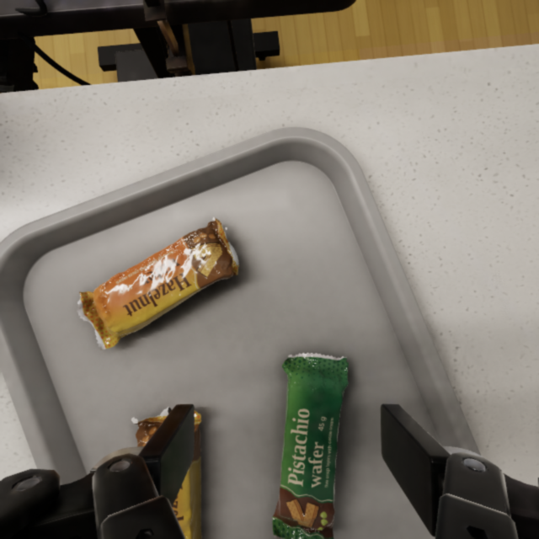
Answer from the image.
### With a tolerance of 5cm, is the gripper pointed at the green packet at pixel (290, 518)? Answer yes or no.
no

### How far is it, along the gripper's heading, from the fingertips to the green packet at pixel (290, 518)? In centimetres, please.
8cm

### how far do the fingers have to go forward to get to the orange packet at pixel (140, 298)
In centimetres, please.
8cm

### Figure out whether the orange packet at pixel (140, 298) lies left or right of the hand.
left

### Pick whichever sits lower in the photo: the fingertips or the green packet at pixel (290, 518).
the green packet at pixel (290, 518)

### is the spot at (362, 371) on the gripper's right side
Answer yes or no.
yes

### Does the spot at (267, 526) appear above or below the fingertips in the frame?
below

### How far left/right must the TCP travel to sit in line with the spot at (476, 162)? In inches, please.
right: 7in

